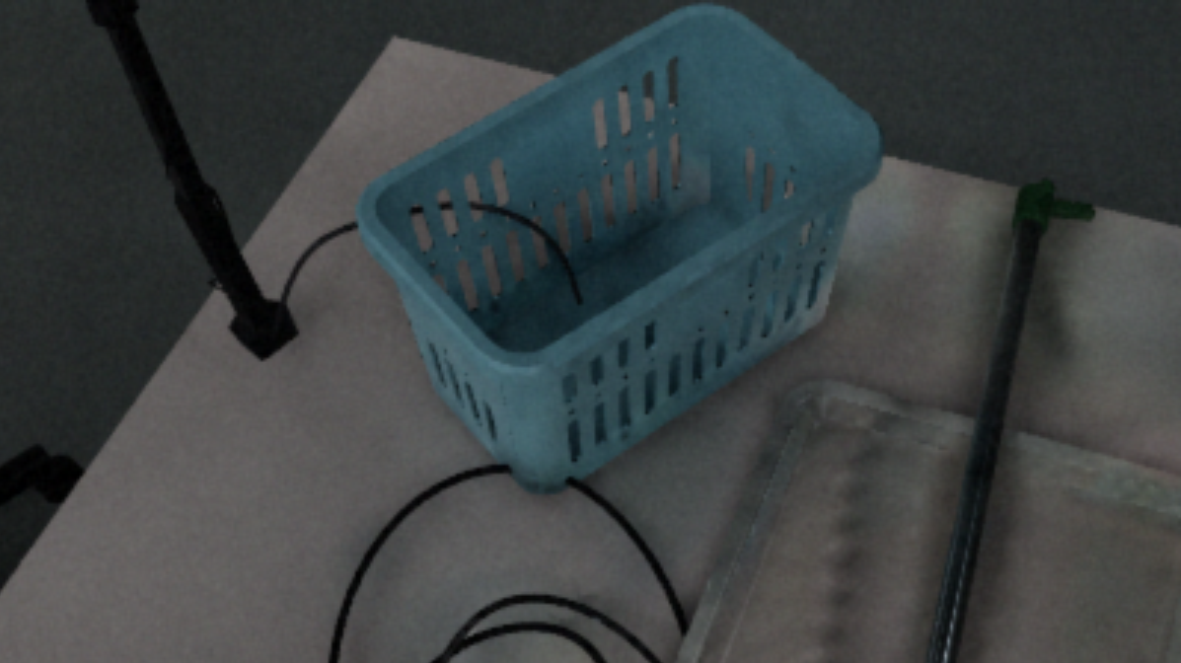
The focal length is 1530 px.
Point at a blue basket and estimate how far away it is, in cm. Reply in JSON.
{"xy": [519, 356], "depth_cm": 81.8}
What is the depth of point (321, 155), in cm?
113.5
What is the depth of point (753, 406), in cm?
98.6
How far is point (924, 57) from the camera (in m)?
2.17
